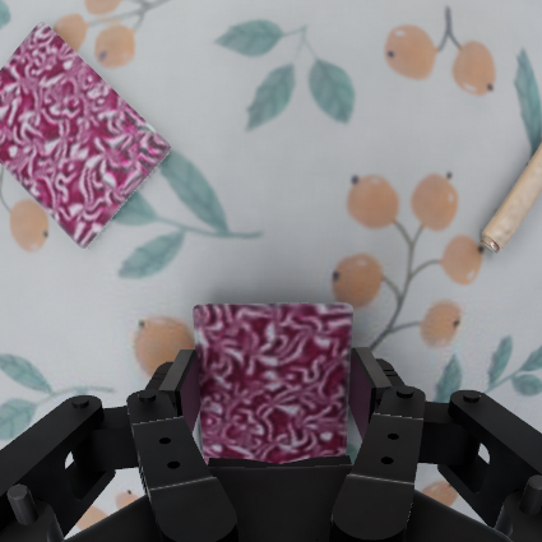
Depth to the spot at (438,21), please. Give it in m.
0.142 m.

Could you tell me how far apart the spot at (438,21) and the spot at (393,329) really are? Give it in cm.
13.2 cm.

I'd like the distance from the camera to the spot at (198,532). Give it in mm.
52 mm.

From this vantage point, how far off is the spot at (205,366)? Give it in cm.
14.7 cm.

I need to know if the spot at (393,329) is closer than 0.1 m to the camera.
No.

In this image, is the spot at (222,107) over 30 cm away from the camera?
No.

